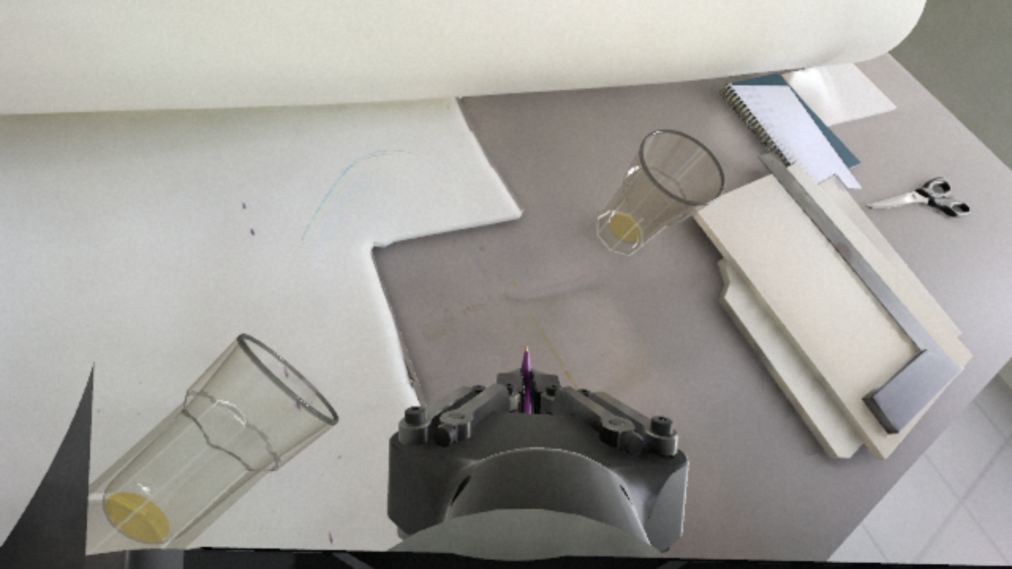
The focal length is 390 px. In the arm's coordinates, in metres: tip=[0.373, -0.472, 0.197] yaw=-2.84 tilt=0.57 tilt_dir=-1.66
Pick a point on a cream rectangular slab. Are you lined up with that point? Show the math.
Cream rectangular slab: pixel (796, 263)
Going straight down, the gripper lands at: (485, 401)
Error right in the image ≈ 0.380 m
Error up in the image ≈ 0.196 m
Image right, in the arm's axes = (cos(yaw), sin(yaw)) = (cos(-2.84), sin(-2.84)) = (-0.955, -0.297)
Image up, in the arm's axes = (-sin(yaw), cos(yaw)) = (0.297, -0.955)
Move = error right × image right + error up × image up = 0.380 × (-0.955, -0.297) + 0.196 × (0.297, -0.955) = (-0.305, -0.300) m
Target = tip + move = (0.373, -0.472) + (-0.305, -0.300) = (0.068, -0.772) m
Length of the move = √((-0.305)² + (-0.300)²) = 0.428 m
Lined up (within 0.02 m)? 0.428 ≥ 0.02, so no
